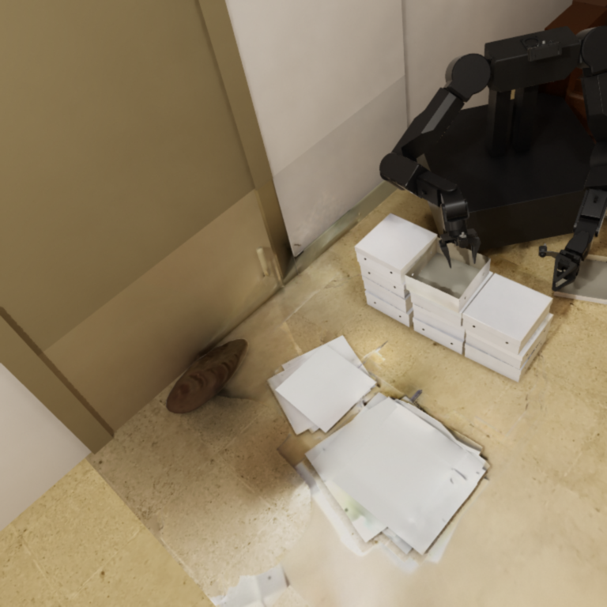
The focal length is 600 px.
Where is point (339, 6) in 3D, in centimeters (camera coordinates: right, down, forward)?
(11.3, -93.2, 187.9)

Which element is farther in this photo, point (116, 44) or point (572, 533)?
point (572, 533)

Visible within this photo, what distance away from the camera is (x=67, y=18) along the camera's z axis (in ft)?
4.365

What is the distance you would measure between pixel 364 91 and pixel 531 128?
24.53 inches

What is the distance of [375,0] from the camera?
6.499ft

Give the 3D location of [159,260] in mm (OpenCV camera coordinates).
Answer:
(-449, -134, 1862)

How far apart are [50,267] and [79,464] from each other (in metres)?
0.785

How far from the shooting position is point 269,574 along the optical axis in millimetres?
1708

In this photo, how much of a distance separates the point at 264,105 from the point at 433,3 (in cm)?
86.7

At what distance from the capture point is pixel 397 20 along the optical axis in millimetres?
2107

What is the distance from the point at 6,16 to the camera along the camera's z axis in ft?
4.081

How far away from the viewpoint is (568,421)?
6.024ft

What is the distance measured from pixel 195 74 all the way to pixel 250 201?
498mm

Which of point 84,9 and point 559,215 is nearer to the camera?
point 84,9

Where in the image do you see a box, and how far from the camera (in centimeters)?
(517,348), 181.5 centimeters

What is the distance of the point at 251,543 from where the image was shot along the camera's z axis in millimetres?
1771

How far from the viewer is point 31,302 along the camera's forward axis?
5.279 ft

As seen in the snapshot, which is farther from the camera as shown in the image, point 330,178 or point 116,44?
point 330,178
